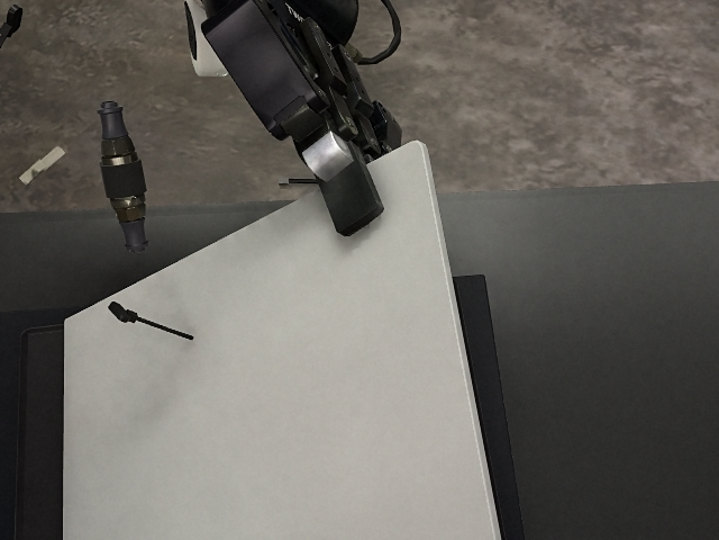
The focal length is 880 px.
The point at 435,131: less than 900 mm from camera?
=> No.
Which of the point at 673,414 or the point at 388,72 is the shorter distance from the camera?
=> The closer one is the point at 673,414.
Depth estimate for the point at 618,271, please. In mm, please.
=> It's 638 mm away.
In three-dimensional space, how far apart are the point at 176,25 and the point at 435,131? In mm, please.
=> Looks like 585 mm.
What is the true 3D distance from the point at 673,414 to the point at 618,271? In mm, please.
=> 109 mm
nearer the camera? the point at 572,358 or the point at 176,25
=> The point at 572,358.
